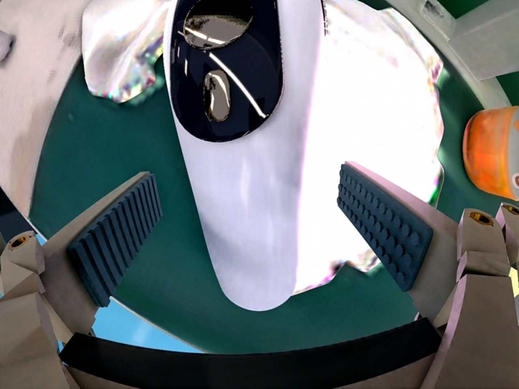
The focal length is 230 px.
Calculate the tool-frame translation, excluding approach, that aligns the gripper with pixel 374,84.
To line the gripper up with pixel 374,84 in its own frame, it should move 3.0 inches to the right and 2.0 inches up.
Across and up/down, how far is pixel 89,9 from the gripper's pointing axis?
Go 4.6 inches to the left and 4.8 inches up.
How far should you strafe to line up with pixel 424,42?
Just about 4.9 inches to the right.
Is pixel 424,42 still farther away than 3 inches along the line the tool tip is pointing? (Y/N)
N
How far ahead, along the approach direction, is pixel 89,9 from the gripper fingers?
Still 1.8 inches.
